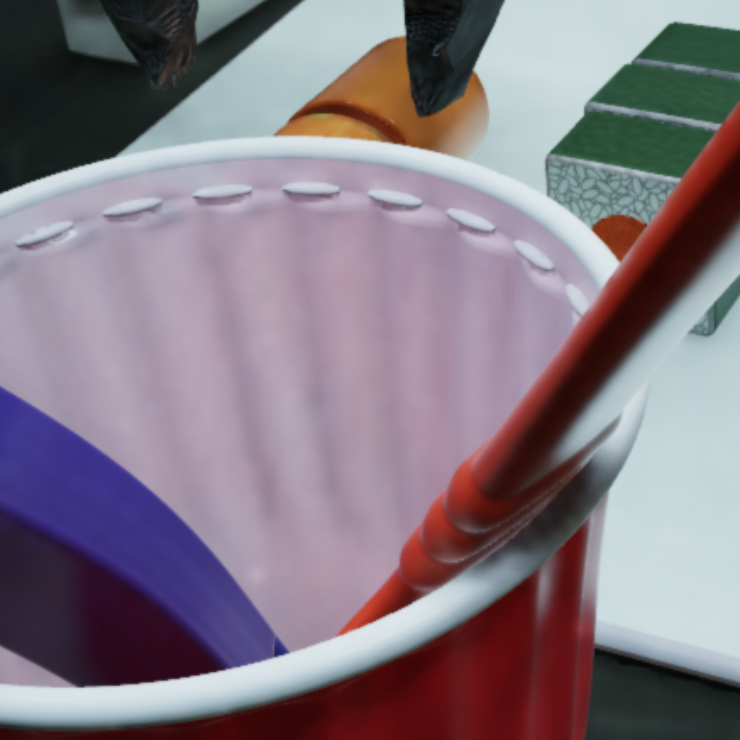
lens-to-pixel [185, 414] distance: 23.3 centimetres
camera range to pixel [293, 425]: 23.6 centimetres
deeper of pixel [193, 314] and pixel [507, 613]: pixel [193, 314]
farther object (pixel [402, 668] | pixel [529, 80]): pixel [529, 80]
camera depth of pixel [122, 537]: 17.6 centimetres
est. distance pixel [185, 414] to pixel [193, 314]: 1.5 centimetres
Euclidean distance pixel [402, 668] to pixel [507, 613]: 1.3 centimetres
